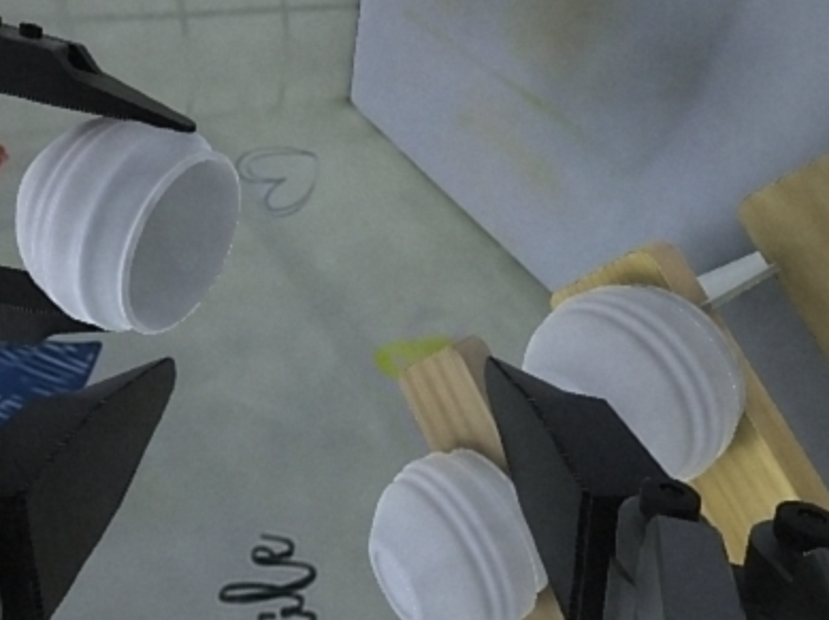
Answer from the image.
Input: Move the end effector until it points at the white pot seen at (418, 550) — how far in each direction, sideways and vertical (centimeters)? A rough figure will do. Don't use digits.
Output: right two centimetres, then down eight centimetres
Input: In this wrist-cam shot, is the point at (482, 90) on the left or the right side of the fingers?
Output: right
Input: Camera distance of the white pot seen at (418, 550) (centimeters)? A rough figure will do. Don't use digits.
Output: nineteen centimetres
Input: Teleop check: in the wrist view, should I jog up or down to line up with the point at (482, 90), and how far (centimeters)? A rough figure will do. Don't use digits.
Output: up seven centimetres
